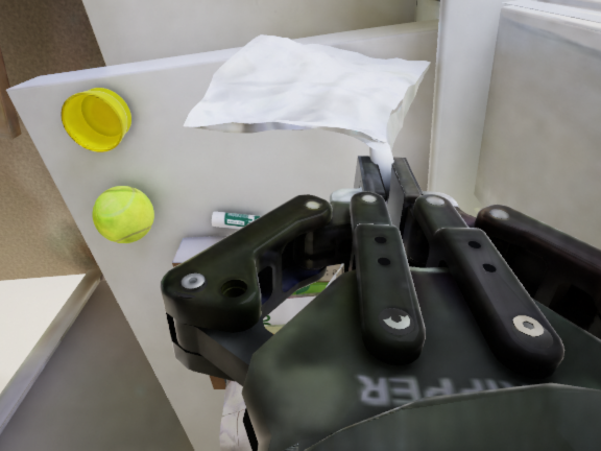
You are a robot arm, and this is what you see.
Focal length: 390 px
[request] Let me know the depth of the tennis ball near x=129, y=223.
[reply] 41.4 centimetres
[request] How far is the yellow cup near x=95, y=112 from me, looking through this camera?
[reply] 40.0 centimetres
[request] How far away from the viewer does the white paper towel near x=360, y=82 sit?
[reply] 22.0 centimetres
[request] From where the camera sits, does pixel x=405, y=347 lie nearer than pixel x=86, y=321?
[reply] Yep
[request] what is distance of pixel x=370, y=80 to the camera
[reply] 22.8 centimetres
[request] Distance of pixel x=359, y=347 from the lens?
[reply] 7.9 centimetres
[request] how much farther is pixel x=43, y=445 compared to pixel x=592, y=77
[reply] 101.6 centimetres
